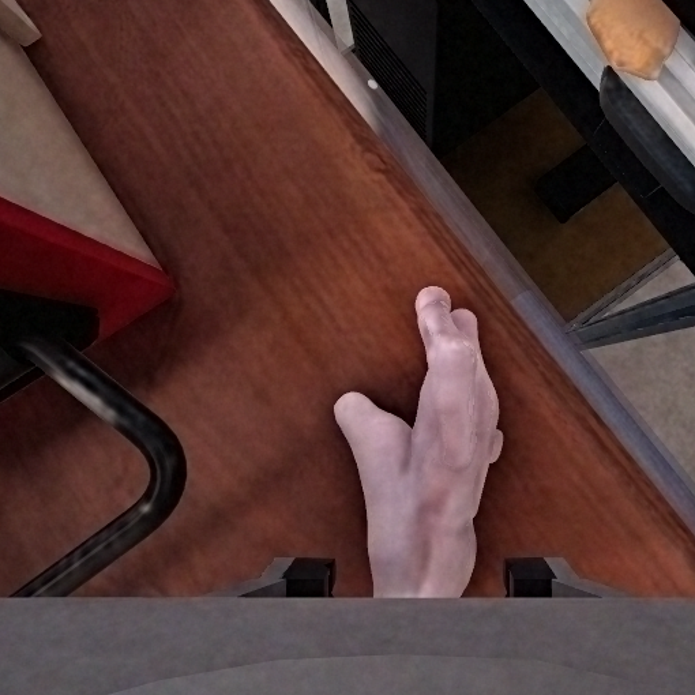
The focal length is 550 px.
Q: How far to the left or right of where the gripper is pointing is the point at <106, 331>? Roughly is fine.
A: 10 cm left.
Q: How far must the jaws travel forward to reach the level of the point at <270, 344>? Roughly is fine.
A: Around 3 cm.
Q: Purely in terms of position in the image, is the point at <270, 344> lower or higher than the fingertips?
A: Higher.
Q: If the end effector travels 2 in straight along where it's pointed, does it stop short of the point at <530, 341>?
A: No.
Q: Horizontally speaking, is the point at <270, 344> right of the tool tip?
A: No.
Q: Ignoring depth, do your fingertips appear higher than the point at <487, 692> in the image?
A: Yes.
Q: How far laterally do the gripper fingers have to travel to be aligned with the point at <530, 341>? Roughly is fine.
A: 4 cm right.
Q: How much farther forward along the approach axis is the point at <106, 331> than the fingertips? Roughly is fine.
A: Around 2 cm.
